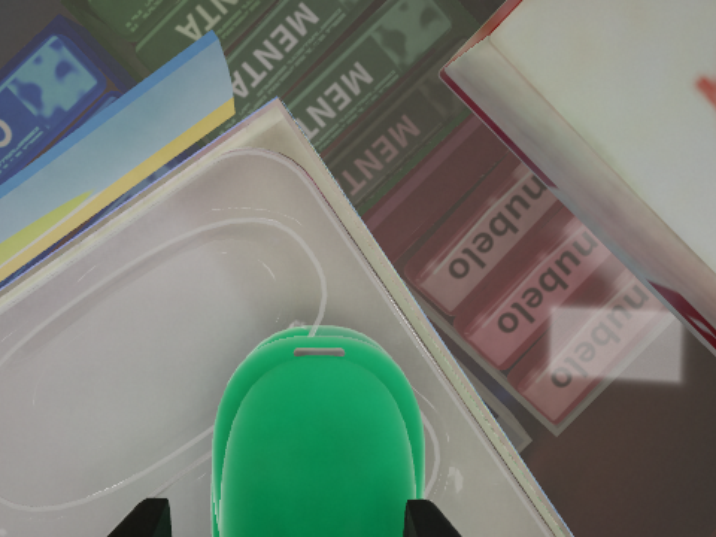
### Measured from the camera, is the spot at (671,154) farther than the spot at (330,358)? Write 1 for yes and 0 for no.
0

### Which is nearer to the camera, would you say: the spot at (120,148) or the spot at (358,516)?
the spot at (120,148)

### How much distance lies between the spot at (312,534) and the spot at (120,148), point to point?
about 6.2 centimeters

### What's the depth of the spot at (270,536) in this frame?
about 11.7 centimeters

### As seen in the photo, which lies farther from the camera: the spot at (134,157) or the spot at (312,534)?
the spot at (312,534)

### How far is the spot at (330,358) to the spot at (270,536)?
about 2.4 centimeters

